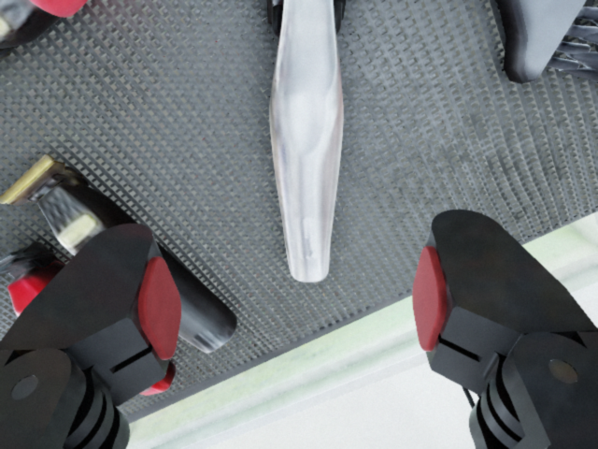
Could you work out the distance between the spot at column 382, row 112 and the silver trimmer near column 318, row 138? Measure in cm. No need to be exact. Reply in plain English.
The estimated distance from the silver trimmer near column 318, row 138 to the spot at column 382, row 112 is 5 centimeters.
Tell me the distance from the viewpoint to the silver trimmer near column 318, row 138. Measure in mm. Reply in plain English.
The camera sees the silver trimmer near column 318, row 138 at a depth of 159 millimeters.
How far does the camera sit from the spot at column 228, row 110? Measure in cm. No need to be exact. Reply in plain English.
The depth of the spot at column 228, row 110 is 19 centimeters.
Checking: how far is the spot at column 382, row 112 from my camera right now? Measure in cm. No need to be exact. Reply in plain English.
Looking through the camera, the spot at column 382, row 112 is about 19 centimeters away.
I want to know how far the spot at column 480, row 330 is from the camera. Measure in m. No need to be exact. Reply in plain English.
In this image, the depth of the spot at column 480, row 330 is roughly 0.10 meters.
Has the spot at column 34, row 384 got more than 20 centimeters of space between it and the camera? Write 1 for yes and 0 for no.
0
